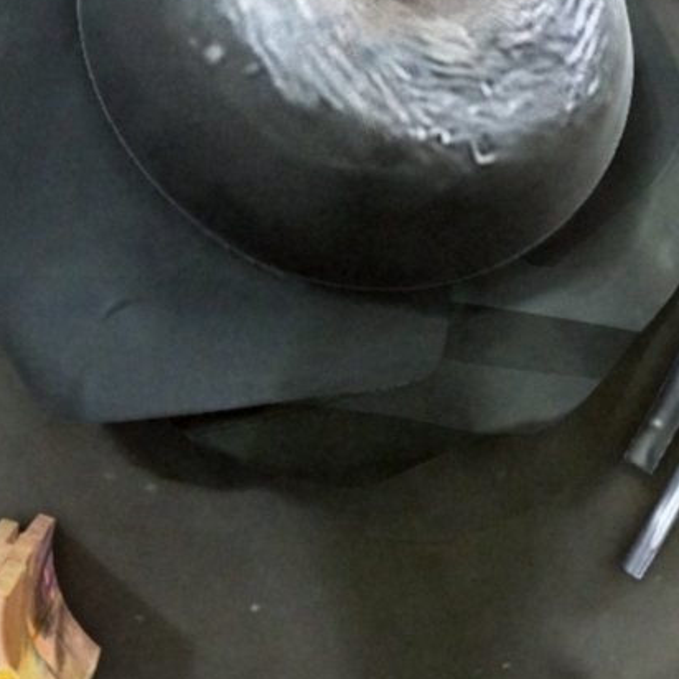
**Where along the depth axis is point (454, 76), counting from the camera?**
168 millimetres

**Where along the depth axis is point (622, 289), counting from the camera?**
240 millimetres

**Where along the depth axis is point (190, 135), counting from the camera?**
177 millimetres

